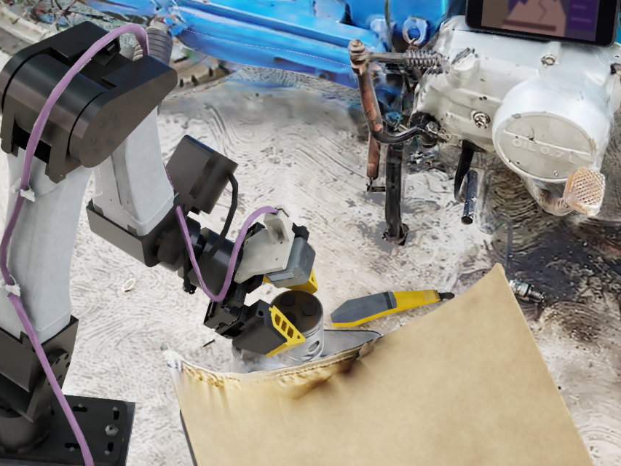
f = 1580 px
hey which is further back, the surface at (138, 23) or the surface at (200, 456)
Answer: surface at (138, 23)
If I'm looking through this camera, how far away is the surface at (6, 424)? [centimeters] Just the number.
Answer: 144
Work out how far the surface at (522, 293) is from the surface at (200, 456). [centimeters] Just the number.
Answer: 63
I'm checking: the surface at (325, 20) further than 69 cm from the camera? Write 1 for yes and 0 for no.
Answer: 1
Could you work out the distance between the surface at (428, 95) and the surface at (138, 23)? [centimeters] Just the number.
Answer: 33
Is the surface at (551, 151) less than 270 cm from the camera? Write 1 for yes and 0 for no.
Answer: 1
